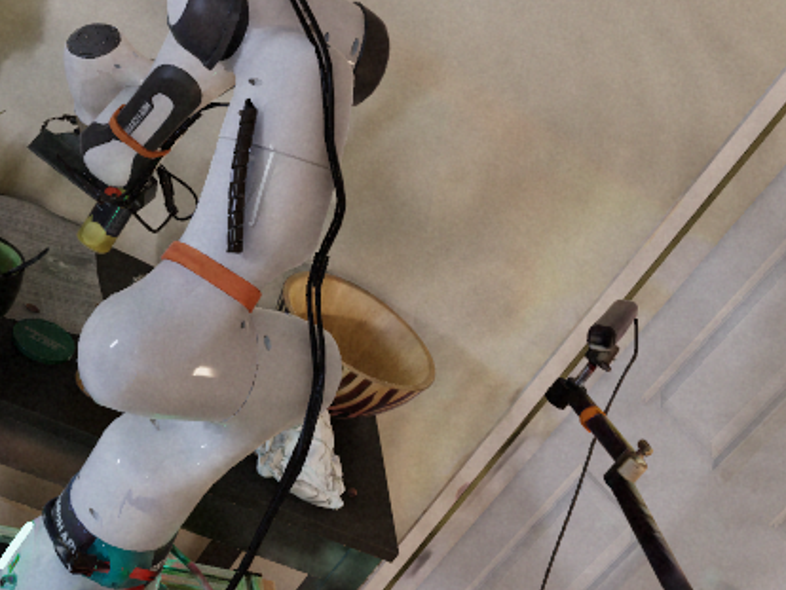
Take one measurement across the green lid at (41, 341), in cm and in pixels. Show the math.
True span: about 8.6 cm
Endpoints: (13, 341), (73, 341)
Span in the image = 73 - 13 = 60 px
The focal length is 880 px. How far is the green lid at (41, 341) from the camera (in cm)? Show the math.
Depth = focal length * true span / span in the image = 880 * 8.6 / 60 = 126.1 cm
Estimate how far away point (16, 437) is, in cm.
117.4
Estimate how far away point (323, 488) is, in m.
1.321
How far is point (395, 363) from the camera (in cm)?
163.5
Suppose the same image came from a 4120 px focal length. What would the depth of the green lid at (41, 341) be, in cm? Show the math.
Depth = focal length * true span / span in the image = 4120 * 8.6 / 60 = 590.5 cm
